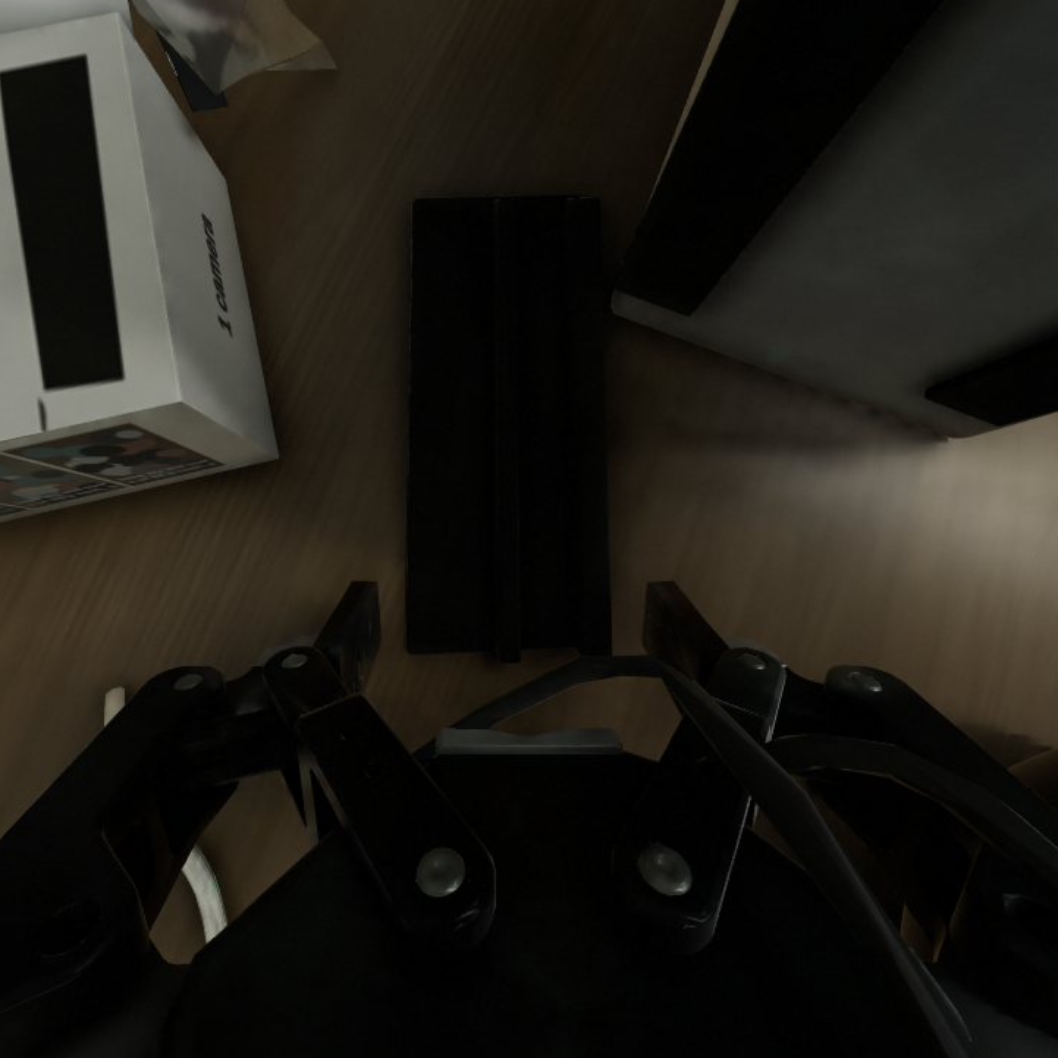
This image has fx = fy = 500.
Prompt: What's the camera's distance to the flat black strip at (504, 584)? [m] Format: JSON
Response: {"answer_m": 0.159}

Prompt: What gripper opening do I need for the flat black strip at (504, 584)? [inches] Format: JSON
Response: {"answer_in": 2.6}

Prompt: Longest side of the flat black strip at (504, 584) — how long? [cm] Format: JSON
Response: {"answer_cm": 15.7}

